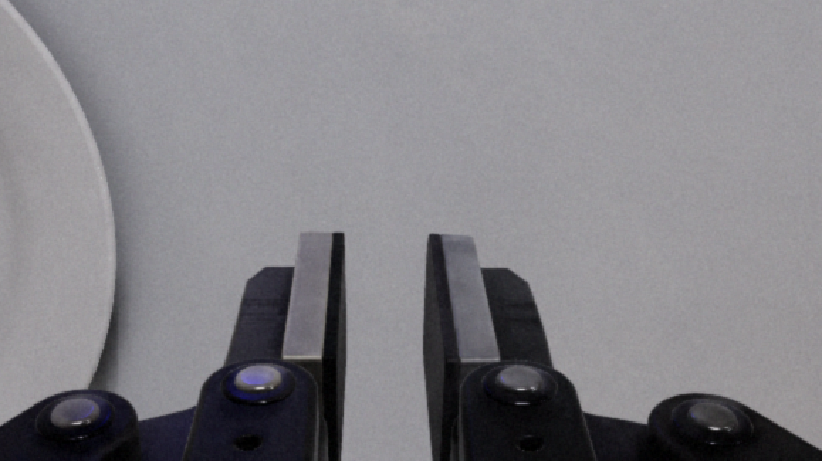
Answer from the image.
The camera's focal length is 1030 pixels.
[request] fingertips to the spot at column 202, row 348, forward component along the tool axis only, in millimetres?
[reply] 125 mm.
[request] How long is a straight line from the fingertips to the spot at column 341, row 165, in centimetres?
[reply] Something like 13.9 cm.
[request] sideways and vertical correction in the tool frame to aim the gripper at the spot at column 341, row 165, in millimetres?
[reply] Move 10 mm left and 32 mm down.
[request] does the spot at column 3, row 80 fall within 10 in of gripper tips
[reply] yes
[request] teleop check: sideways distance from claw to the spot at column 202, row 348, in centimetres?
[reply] 5.0 cm left, roughly.
